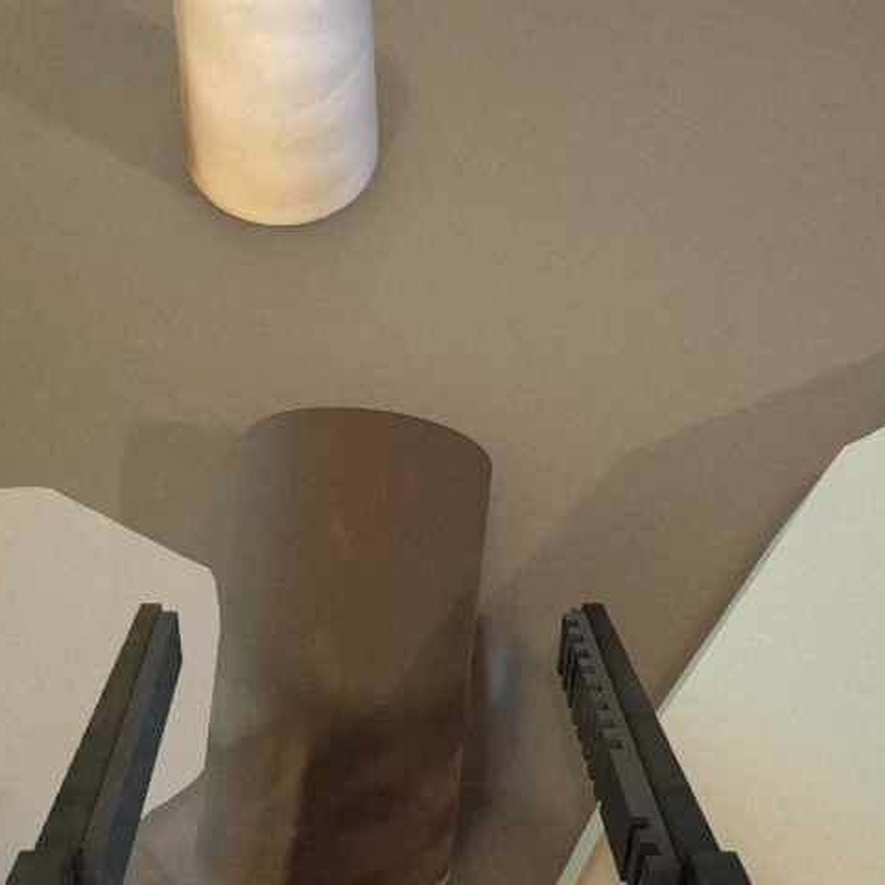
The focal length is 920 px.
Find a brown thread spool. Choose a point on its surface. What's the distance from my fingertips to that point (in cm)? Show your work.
Where the fingertips would meet: at (371, 635), depth ~ 16.2 cm
Brown thread spool: at (349, 732), depth ~ 16.2 cm
Forward = object depth - fingertip depth = 16.2 - 16.2 = 0.0 cm
Right of the fingertips ~ -0.4 cm
Down from the fingertips ~ 1.7 cm
Distance = sqrt(forward**2 + right**2 + down**2) = sqrt(0.0**2 + (-0.4)**2 + 1.7**2) = 1.7 cm
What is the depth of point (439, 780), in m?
0.168
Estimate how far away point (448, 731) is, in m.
0.172
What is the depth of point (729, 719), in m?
0.164
